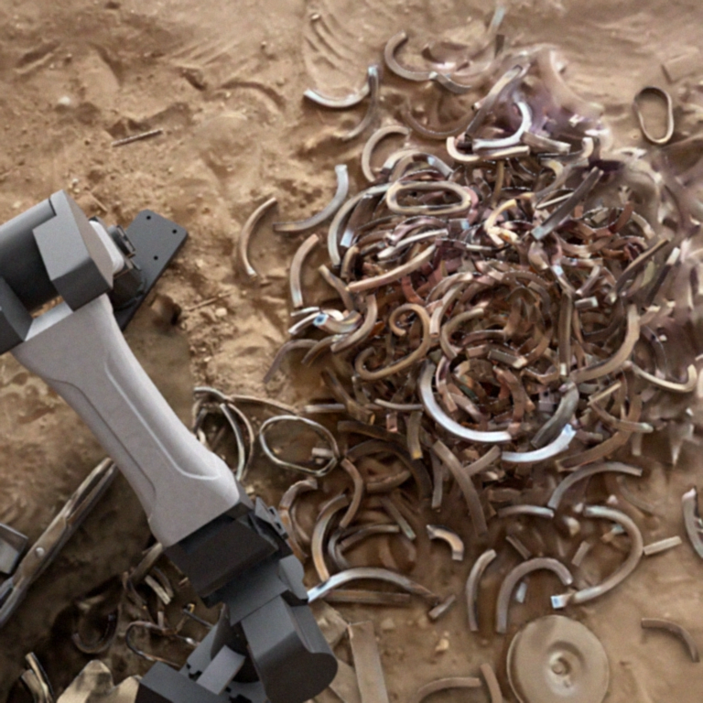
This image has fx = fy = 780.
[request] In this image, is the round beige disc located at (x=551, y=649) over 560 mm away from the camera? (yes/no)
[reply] yes
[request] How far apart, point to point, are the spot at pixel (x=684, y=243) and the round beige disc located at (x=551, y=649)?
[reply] Roughly 459 mm.
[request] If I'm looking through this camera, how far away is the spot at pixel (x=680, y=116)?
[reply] Maybe 907 mm.
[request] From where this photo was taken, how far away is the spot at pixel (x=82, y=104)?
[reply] 1033 mm.
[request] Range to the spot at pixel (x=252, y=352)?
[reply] I'd estimate 903 mm.
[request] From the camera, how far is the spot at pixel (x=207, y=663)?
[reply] Roughly 662 mm.
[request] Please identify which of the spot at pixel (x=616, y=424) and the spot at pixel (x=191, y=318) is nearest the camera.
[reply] The spot at pixel (x=616, y=424) is nearer.
